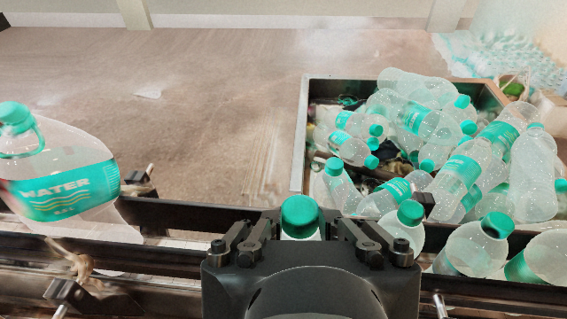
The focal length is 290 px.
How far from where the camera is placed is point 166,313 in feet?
1.955

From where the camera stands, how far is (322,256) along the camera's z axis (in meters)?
0.130

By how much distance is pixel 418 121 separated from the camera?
2.195 ft

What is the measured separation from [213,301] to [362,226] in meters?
0.085

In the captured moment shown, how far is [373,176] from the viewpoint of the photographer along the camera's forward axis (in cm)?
72.5

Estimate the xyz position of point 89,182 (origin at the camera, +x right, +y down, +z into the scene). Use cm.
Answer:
(-29.8, 3.5, 44.7)

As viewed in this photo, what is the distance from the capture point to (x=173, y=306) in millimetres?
557

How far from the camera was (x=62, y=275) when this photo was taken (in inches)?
20.76

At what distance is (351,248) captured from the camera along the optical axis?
0.138 meters

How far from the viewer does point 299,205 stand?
22.3cm

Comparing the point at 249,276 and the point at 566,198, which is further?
the point at 566,198

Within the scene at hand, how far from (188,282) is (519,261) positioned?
523 millimetres

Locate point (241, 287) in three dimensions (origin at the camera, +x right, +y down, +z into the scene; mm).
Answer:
(-16, 48, 109)

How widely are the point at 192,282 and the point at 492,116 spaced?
2.990 ft

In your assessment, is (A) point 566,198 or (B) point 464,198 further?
(A) point 566,198

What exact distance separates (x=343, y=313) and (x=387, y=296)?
1.66 inches

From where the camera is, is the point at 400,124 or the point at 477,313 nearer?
the point at 477,313
